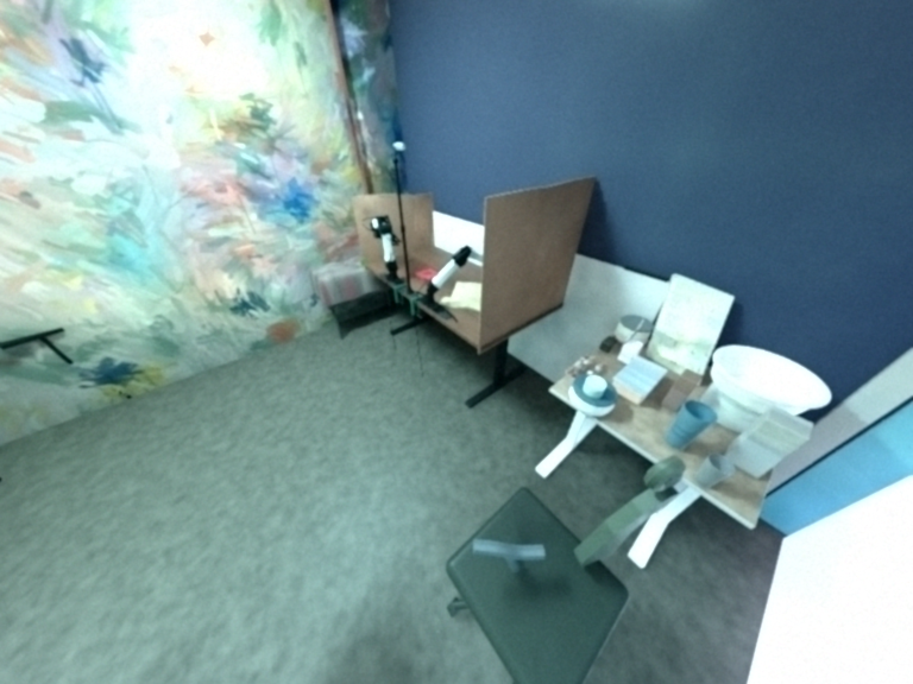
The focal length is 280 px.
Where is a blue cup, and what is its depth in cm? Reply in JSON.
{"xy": [698, 412], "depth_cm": 101.7}
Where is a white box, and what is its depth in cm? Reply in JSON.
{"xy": [760, 448], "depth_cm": 92.8}
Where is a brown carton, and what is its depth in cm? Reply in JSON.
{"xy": [671, 398], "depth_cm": 118.6}
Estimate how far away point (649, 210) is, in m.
1.37
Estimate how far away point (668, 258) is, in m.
1.38
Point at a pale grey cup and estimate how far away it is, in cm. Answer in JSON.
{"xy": [724, 467], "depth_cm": 92.1}
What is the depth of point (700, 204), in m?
1.22
